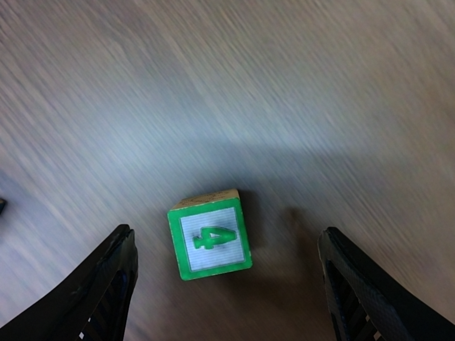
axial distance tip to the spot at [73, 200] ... 3.2 centimetres
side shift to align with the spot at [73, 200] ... Left: 7.8 centimetres
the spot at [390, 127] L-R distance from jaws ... Right: 8.2 centimetres
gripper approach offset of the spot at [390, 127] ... 5.3 centimetres
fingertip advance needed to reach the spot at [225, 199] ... 1.0 centimetres
